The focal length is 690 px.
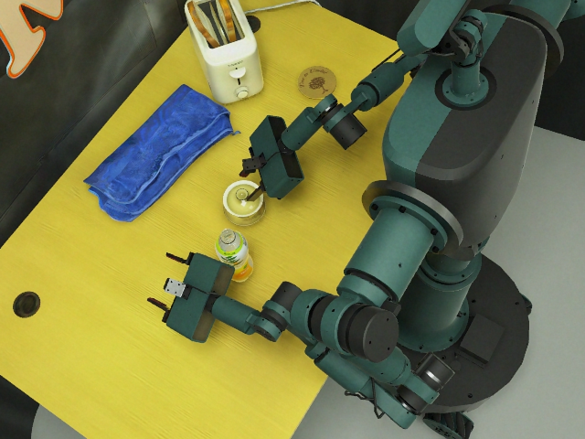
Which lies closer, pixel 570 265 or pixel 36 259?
pixel 36 259

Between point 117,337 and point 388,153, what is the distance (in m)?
0.77

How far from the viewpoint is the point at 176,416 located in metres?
1.40

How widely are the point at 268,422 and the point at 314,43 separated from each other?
943 mm

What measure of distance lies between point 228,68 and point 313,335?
78.3cm

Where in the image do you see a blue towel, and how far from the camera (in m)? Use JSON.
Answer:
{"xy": [176, 148], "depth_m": 1.619}

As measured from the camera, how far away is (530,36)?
1.07 meters

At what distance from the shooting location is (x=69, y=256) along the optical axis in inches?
61.35

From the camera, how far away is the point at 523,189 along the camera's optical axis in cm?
239.1

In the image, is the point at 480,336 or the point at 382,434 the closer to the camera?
the point at 480,336

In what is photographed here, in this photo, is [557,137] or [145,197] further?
[557,137]

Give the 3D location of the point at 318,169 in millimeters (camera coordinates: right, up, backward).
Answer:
(61, 117, -1621)

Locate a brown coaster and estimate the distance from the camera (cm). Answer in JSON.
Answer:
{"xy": [309, 82], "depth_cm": 171.6}

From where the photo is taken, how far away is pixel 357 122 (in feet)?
4.22

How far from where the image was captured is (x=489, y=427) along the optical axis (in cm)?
207.5

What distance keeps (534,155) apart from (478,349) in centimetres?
89.0

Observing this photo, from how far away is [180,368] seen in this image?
56.83 inches

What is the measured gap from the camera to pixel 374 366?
1124 millimetres

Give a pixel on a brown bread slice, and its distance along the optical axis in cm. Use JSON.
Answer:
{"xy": [207, 30], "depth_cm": 158.1}

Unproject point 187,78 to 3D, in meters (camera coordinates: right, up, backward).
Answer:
(-0.264, 0.356, -1.744)
